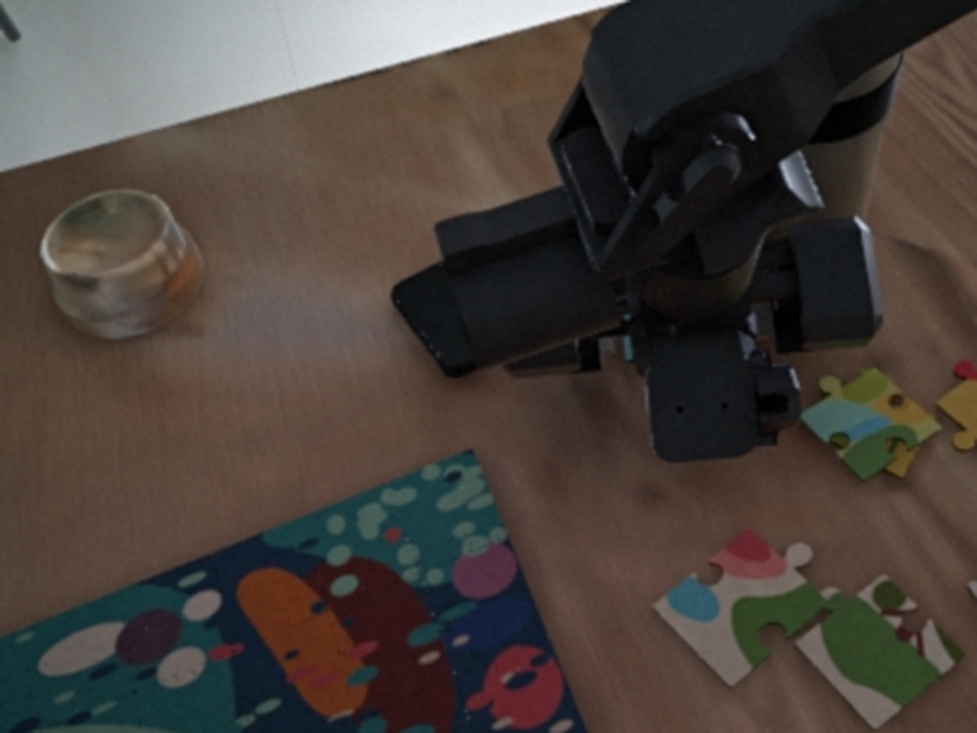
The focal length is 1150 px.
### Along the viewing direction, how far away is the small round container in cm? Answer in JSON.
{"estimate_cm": 65.9}

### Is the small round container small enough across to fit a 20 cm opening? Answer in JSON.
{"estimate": true}

